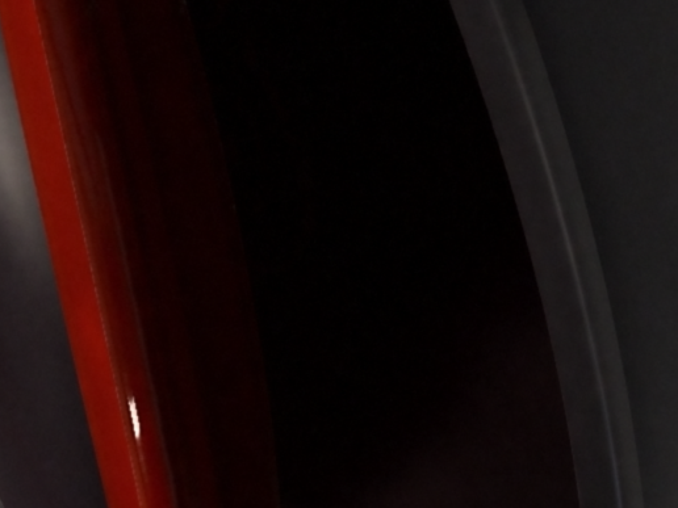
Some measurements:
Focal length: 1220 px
Q1. How far from the red plate at x=132, y=104 is the surface at x=556, y=179? Tell me briefly.
A1. Straight line: 6.3cm.

Q2. What's the distance from my viewpoint to the red plate at x=132, y=104? Answer in a sentence.
A2. The camera is 14.7cm from the red plate at x=132, y=104.

Q3. Which is the closer of the two, the surface at x=279, y=347 or the surface at x=548, y=89? Answer in a sentence.
A3. That would be the surface at x=548, y=89.

